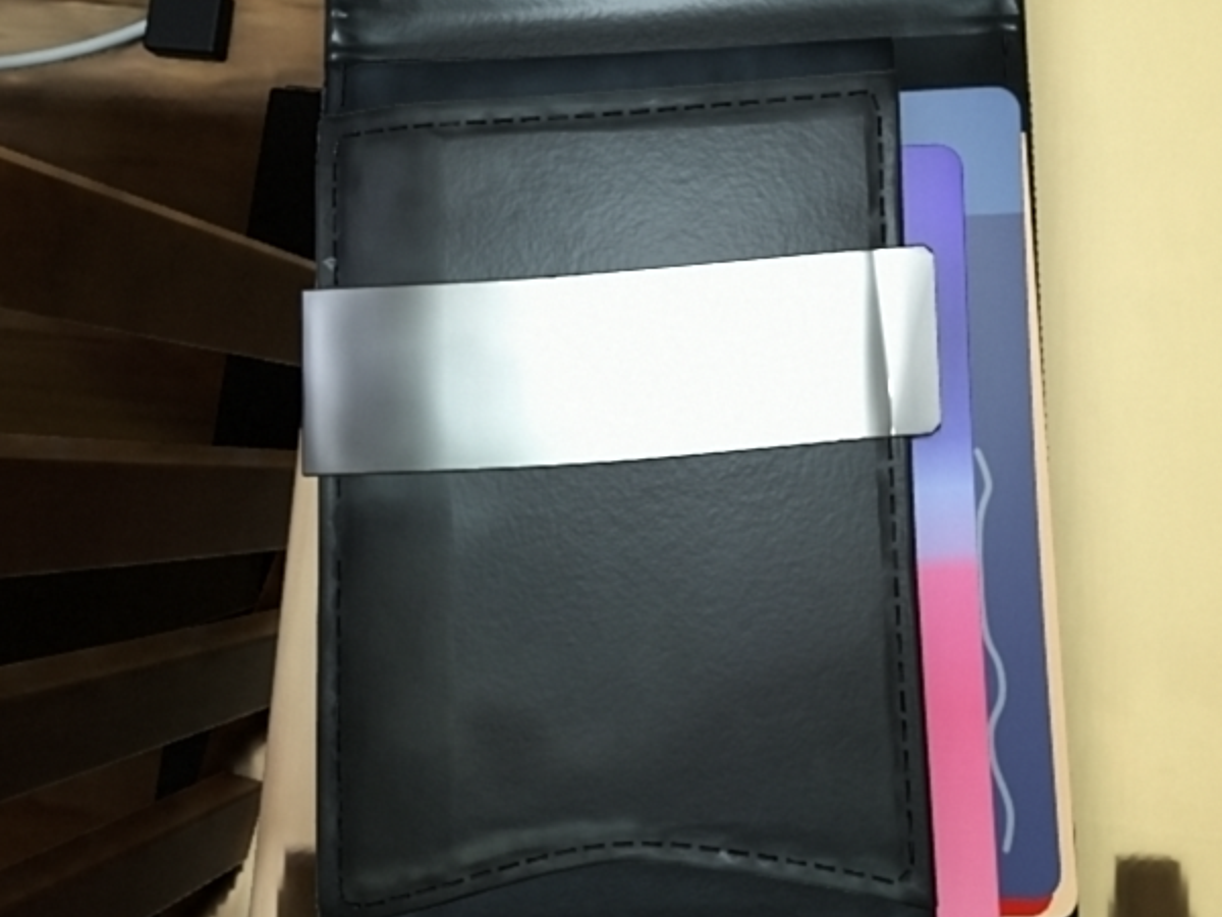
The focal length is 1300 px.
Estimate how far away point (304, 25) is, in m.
0.962
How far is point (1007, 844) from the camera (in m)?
0.135
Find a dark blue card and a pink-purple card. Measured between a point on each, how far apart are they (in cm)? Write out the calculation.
Dark blue card: pixel (990, 176), depth ≈ 14.2 cm
Pink-purple card: pixel (964, 885), depth ≈ 13.4 cm
Difference across the image ≈ 7.4 cm
Depth difference = 14.2 − 13.4 = 0.8 cm
Total distance = √(difference across the image² + depth difference²) = √(7.4² + 0.8²) = 7.4 cm
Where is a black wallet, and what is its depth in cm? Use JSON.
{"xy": [691, 371], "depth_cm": 13.7}
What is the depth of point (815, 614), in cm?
13.6
